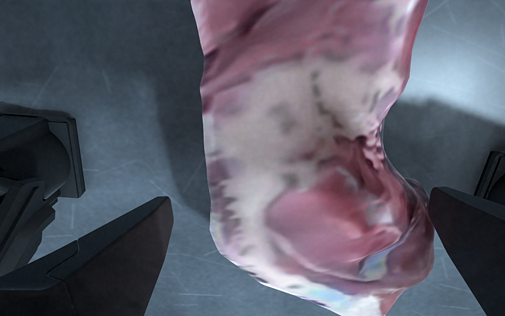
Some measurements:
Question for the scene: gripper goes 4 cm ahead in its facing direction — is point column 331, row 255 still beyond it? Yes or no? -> no
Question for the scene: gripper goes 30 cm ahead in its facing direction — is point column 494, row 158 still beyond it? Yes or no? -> no
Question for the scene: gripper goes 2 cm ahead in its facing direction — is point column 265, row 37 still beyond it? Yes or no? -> yes
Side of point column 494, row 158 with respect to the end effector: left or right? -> Right, that's it.
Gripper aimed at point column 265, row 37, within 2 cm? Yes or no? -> no
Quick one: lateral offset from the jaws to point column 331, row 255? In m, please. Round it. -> Roughly 0.02 m right for point column 331, row 255.
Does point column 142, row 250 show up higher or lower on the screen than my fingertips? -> Point column 142, row 250 is lower in the photo.
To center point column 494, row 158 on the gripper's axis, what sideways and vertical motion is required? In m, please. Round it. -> The gripper should go 0.16 m right and 0.03 m down.
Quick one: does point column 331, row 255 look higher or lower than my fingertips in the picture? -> Point column 331, row 255 is lower in the picture.
